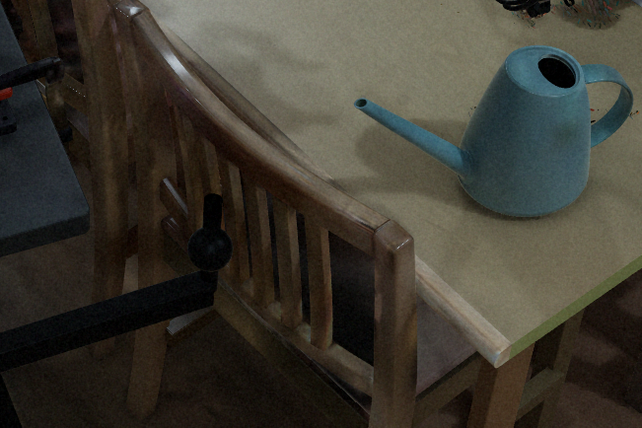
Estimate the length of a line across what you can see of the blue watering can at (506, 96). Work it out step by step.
Physical size ≈ 17.0 cm
Edges: (450, 169), (547, 45)
Size in the image = √((547 - 450)² + (169 - 45)²) = 157 px
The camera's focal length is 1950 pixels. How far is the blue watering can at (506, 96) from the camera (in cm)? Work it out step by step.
Distance from the camera = focal length × physical size / size in the image = 1950 × 17.0 / 157 = 211.1 cm
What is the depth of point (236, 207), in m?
2.26
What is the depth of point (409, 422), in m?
2.33
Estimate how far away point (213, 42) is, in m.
2.35
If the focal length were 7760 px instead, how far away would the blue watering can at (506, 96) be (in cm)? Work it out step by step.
Distance from the camera = focal length × physical size / size in the image = 7760 × 17.0 / 157 = 840.3 cm
